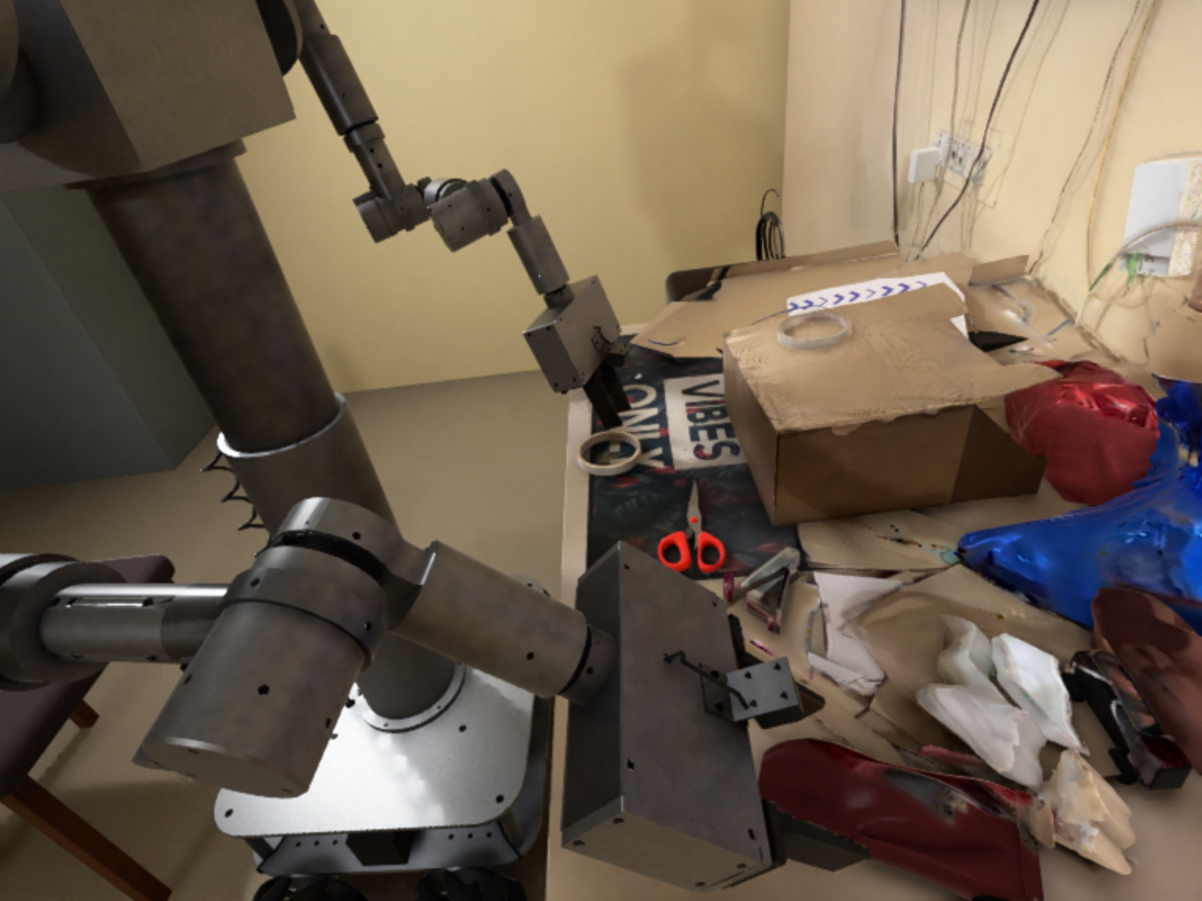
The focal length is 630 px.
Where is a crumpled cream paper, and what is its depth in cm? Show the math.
Pixel: (1094, 825)
Opposite edges: (1062, 844), (1117, 793)
Span in pixels = √((1117 − 1062)² + (844 − 793)²) = 75 px
Actual span ≈ 4.7 cm
Depth = focal length × actual span ÷ span in pixels = 630 × 4.7 ÷ 75 = 39.5 cm
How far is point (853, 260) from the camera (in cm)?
123.9
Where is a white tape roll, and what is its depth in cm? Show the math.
Pixel: (636, 455)
Opposite edges: (577, 458), (639, 448)
Span in pixels = √((639 − 577)² + (458 − 448)²) = 63 px
Actual span ≈ 8.6 cm
Depth = focal length × actual span ÷ span in pixels = 630 × 8.6 ÷ 63 = 86.0 cm
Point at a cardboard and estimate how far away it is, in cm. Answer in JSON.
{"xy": [880, 537], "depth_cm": 64.9}
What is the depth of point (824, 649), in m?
0.55
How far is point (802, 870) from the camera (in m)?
0.42
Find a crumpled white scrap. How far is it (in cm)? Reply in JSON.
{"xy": [1016, 761], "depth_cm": 42.1}
